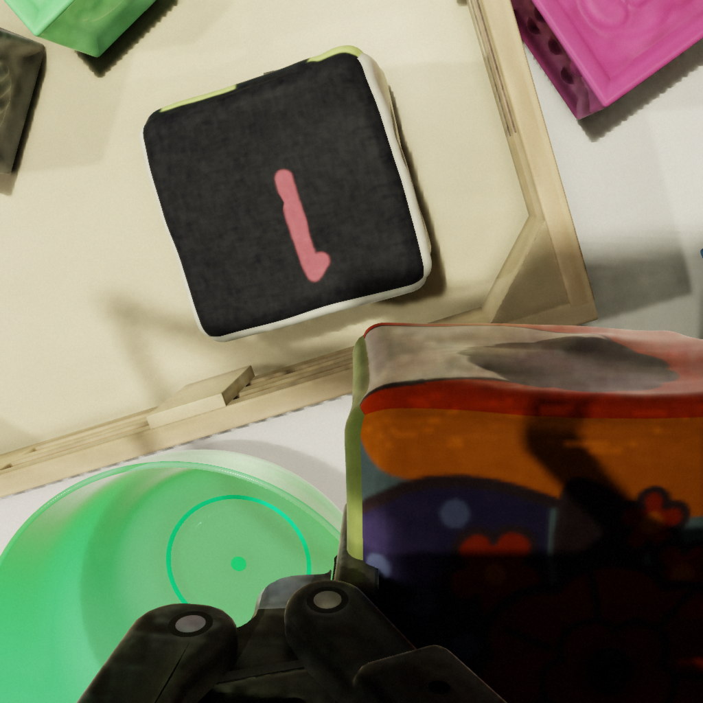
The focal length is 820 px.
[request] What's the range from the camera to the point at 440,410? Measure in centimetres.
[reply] 12.7 centimetres
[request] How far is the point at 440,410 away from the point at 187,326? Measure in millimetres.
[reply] 237 millimetres
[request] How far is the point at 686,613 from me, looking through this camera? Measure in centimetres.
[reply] 12.8 centimetres
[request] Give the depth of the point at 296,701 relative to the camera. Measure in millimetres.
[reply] 111 millimetres
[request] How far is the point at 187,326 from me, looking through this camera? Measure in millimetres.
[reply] 348 millimetres
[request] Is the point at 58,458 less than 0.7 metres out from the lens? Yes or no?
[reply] Yes
